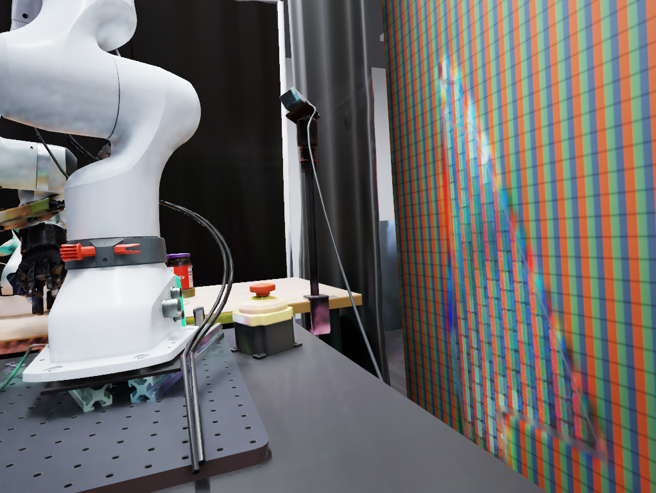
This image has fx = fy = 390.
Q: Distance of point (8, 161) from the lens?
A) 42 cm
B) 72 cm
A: B
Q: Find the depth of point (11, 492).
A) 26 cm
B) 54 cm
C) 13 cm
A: A
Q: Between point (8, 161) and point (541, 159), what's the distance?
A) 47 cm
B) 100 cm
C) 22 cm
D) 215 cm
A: B
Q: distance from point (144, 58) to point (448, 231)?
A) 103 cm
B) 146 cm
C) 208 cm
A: B
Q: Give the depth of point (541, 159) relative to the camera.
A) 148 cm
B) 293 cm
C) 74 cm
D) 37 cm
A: C
